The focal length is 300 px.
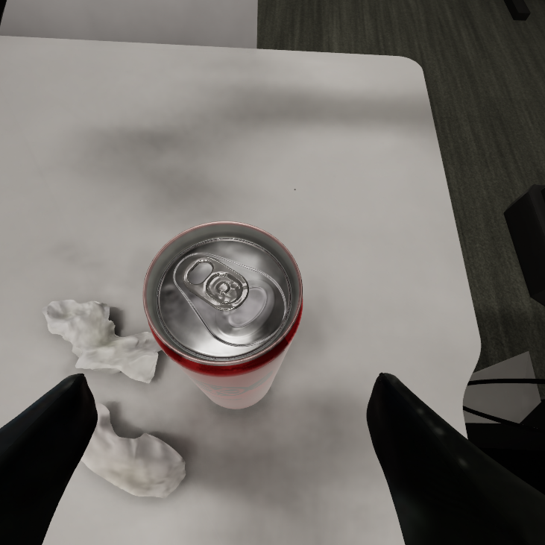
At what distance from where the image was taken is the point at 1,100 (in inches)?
14.31

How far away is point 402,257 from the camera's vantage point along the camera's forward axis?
0.293 m

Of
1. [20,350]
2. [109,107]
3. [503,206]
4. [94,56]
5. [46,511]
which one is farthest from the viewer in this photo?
[503,206]

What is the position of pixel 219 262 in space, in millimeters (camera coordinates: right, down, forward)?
(-20, -3, 107)

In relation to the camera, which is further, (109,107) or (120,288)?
(109,107)

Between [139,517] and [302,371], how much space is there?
0.492 feet

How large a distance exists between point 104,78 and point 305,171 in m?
0.287

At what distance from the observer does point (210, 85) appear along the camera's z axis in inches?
15.79

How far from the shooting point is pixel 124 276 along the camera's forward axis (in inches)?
10.20

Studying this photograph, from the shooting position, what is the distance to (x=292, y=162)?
13.53 inches

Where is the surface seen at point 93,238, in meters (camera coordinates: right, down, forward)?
(-0.172, -0.029, 0.276)

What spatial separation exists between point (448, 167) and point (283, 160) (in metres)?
1.401

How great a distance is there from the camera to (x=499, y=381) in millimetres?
396

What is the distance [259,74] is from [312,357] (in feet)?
1.203

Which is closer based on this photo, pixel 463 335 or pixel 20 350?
pixel 20 350

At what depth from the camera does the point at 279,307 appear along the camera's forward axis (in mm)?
103

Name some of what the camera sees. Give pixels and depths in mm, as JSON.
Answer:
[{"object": "red soda can", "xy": [234, 312], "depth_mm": 99}]

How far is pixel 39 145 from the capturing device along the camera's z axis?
331 millimetres
